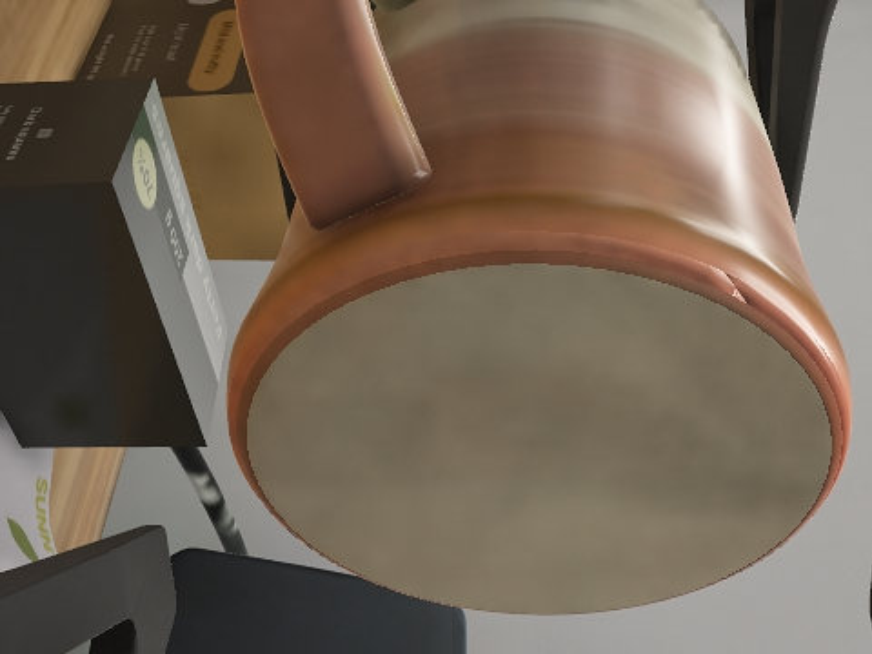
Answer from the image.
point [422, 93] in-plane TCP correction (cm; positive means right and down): [-1, -6]
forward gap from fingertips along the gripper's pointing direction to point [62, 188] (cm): 24
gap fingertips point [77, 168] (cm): 29
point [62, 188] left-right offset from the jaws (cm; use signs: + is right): -16
